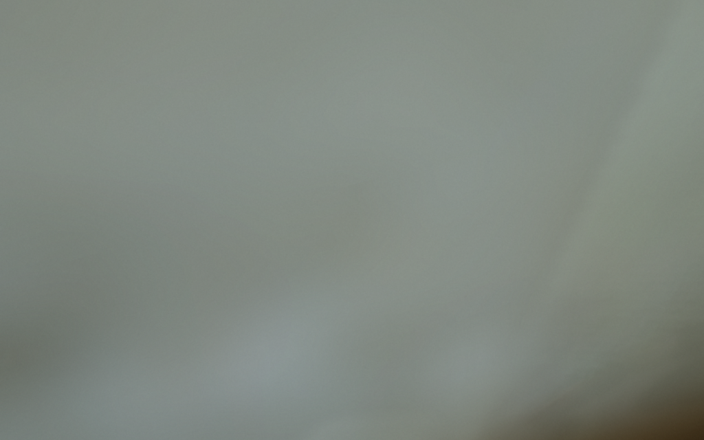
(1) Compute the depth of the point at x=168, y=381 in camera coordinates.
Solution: approx. 5.1 feet
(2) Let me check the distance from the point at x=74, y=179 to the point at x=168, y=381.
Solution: approx. 0.9 feet
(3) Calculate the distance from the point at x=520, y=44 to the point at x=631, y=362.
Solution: approx. 1.6 feet
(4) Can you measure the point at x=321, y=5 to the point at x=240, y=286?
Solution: approx. 1.0 feet
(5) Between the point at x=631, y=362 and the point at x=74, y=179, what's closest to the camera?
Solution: the point at x=74, y=179
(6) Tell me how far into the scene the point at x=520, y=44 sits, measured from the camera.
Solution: approx. 4.6 feet
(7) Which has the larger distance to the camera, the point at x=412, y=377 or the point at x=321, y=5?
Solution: the point at x=412, y=377
